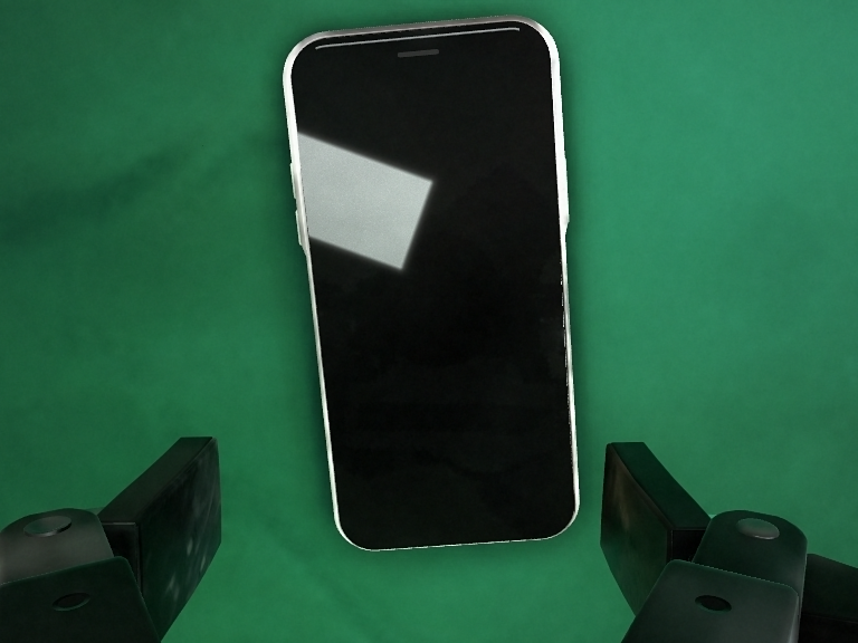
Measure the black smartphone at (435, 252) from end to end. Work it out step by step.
True size: about 14.7 cm
Opposite edges: (416, 23), (461, 544)
Apparent size = sqrt((461 - 416)^2 + (544 - 23)^2) = 523 px
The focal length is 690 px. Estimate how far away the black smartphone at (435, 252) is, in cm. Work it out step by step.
Depth = focal length * true size / apparent size = 690 * 14.7 / 523 = 19.4 cm
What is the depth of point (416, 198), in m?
0.19
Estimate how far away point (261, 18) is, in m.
0.19
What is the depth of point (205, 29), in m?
0.19
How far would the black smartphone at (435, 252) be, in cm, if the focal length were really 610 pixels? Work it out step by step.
Depth = focal length * true size / apparent size = 610 * 14.7 / 523 = 17.1 cm
